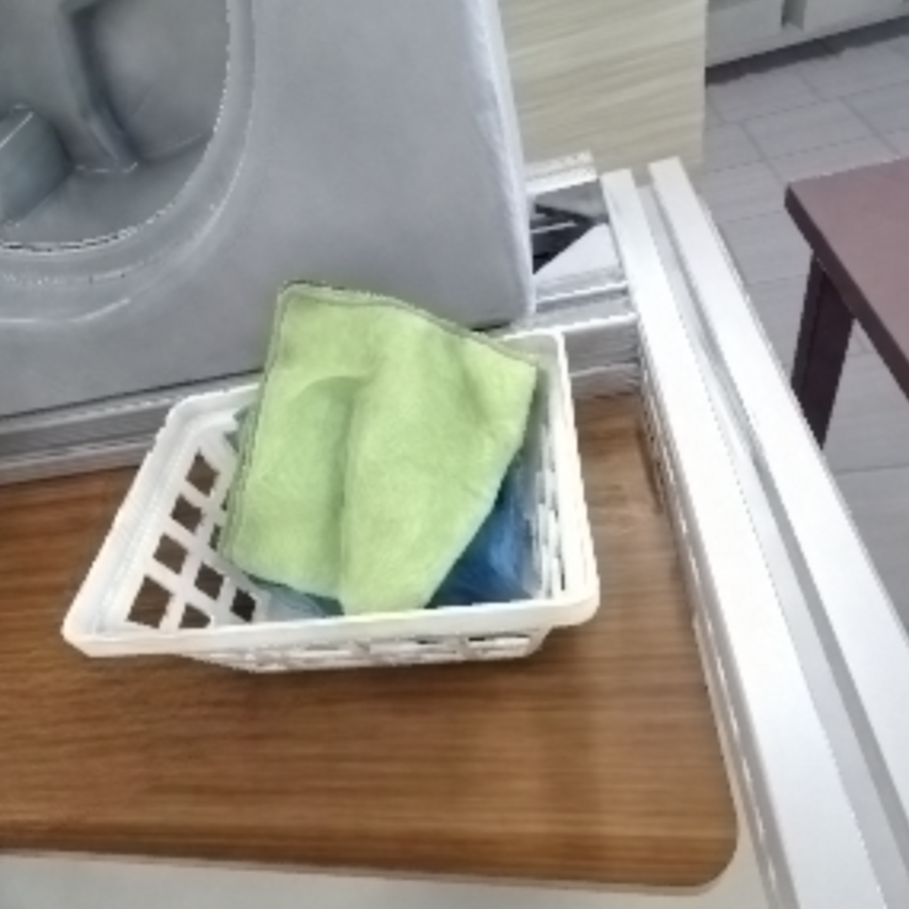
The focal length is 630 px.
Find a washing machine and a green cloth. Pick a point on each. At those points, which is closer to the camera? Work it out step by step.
Washing machine: pixel (371, 170), depth ≈ 21.9 cm
Green cloth: pixel (403, 425), depth ≈ 19.3 cm
Compare the depths: 19.3 < 21.9
Closer to the camera: green cloth
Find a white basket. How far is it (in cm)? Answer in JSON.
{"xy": [208, 416], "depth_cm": 24.1}
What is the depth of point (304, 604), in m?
0.222
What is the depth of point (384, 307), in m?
0.208
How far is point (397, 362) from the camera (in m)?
0.201
